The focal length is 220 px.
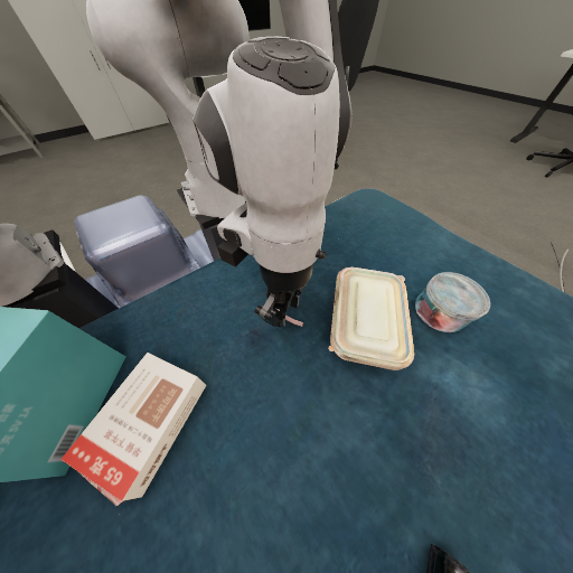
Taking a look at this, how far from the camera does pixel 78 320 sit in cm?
56.5

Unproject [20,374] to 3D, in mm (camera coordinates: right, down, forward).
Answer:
(-293, 97, 245)

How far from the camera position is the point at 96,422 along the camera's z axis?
299mm

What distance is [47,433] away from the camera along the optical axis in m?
0.277

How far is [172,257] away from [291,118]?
60.5cm

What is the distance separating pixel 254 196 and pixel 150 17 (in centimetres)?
40.4

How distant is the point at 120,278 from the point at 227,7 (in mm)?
597

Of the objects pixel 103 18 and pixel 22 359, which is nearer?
pixel 22 359

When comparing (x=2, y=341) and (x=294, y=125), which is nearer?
(x=294, y=125)

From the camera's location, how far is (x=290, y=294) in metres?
0.328

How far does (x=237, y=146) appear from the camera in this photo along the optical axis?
17.2 cm

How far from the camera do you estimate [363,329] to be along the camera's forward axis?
358 millimetres

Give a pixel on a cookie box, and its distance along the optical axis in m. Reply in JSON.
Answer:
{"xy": [140, 450], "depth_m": 0.281}

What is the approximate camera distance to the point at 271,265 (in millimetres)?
254

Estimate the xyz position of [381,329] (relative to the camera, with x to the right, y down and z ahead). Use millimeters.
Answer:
(152, 69, 358)

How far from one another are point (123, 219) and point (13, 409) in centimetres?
48.3

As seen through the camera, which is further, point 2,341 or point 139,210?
point 139,210

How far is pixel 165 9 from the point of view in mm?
340
